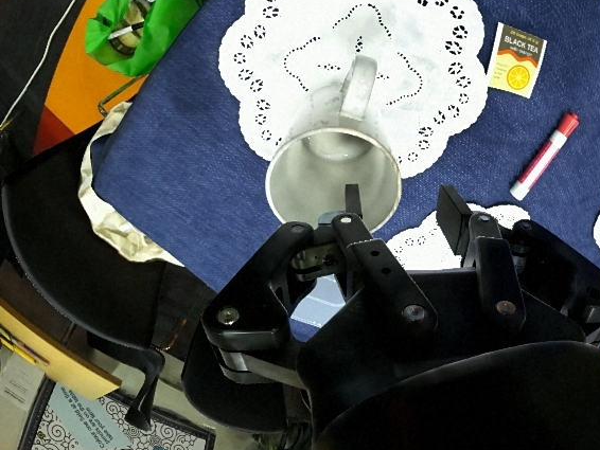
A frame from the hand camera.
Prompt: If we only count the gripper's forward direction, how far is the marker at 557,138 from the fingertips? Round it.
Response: 5 inches.

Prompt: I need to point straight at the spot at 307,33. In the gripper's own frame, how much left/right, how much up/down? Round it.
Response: Left: 2 inches / up: 4 inches.

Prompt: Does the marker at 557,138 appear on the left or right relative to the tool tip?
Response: Right.

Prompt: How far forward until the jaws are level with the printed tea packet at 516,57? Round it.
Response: 5 inches.

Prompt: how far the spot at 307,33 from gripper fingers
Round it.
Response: 7 inches.

